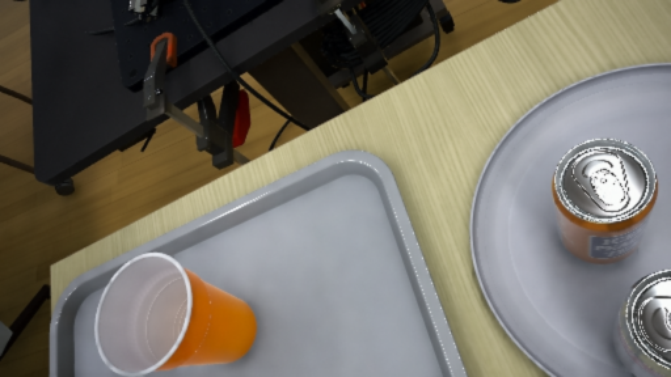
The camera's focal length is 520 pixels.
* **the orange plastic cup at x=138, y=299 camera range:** 17.4 inches
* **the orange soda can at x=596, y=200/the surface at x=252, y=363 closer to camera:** the orange soda can at x=596, y=200
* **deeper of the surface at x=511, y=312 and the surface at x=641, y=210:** the surface at x=511, y=312
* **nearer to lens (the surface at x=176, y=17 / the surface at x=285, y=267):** the surface at x=285, y=267
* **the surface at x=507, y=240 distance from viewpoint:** 16.7 inches
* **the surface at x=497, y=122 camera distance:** 18.4 inches
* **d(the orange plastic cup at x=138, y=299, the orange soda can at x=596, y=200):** 14.1 inches
